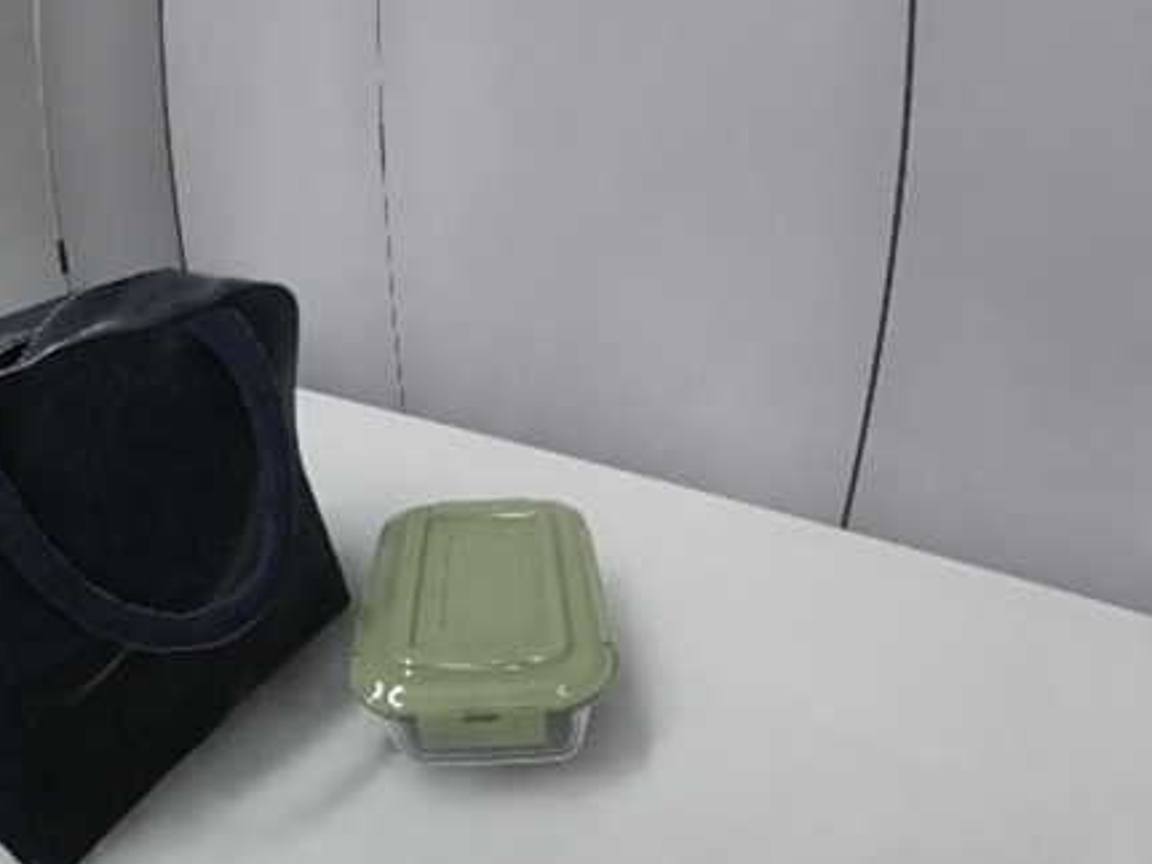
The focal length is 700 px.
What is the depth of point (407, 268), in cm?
56.3
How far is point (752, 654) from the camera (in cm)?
33.9
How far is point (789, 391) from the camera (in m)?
0.432
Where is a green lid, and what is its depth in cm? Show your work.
Location: (525, 603)
Endpoints: (355, 629), (609, 617)
Span in pixels = √((609 - 355)² + (629 - 617)²) = 254 px
True span ≈ 10.3 cm
Depth = focal length × true span / span in pixels = 700 × 10.3 / 254 = 28.4 cm
